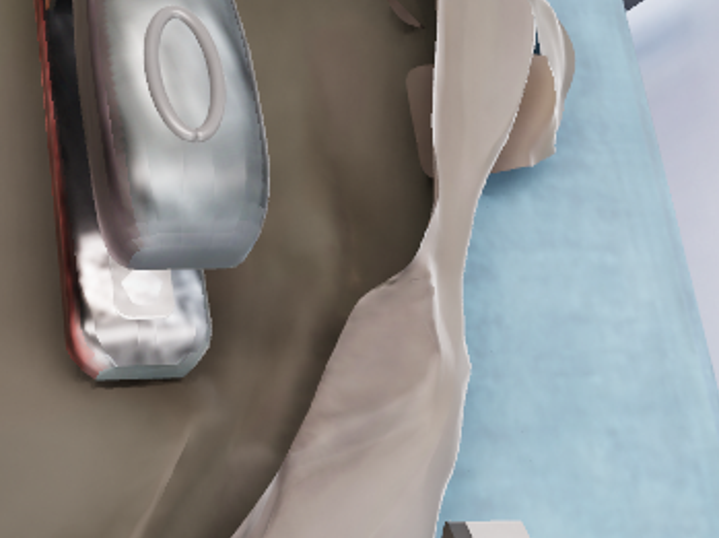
1. Find the distance between the surface at (108, 413) and the camera.
Options: 603 millimetres | 303 millimetres
303 millimetres
2. Does the gap between the lens and the surface at (275, 176) exceed 530 millimetres?
Options: Yes | No
No
3. What's the z-distance of the surface at (326, 479) from the camera?
Options: 189 millimetres | 300 millimetres
300 millimetres
4. How far is the surface at (91, 262) to the surface at (66, 48)?
Options: 32 millimetres | 76 millimetres | 49 millimetres | 20 millimetres
49 millimetres
5. The surface at (66, 48) — depth?
Options: 320 millimetres | 968 millimetres | 557 millimetres | 1683 millimetres
320 millimetres
